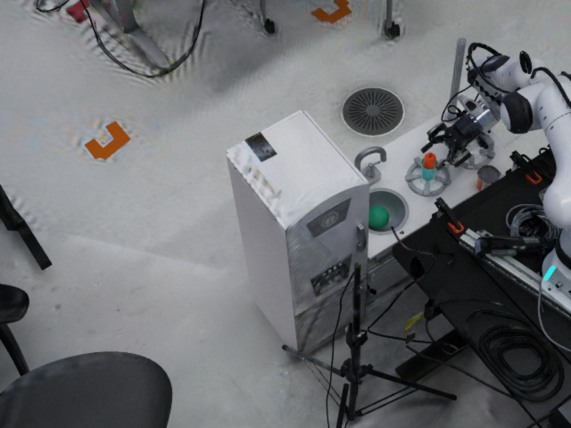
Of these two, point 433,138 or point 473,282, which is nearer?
point 473,282

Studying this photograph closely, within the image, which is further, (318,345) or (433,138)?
(318,345)

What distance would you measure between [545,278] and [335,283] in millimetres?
657

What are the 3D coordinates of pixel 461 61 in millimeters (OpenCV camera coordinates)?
(513, -445, 2727)

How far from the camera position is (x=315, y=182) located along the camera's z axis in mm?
2415

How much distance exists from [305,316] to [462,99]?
0.782 meters

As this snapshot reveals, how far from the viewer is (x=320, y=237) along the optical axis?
2.453m

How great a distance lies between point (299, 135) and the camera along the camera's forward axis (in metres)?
2.500

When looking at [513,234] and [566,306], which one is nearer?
[566,306]

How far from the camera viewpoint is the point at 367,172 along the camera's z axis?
2840 millimetres

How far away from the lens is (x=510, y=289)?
7.691 feet

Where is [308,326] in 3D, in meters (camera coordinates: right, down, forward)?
(0.069, 0.341, 2.834)

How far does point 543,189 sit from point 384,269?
0.584m

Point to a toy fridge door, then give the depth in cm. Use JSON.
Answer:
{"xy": [331, 244], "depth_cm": 251.9}

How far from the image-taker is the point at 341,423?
263.0 centimetres

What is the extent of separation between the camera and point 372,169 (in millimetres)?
2827

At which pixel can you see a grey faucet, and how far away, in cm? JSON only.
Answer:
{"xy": [382, 154], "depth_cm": 275.2}

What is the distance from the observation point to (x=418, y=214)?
2.788 m

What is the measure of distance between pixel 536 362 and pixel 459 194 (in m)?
0.705
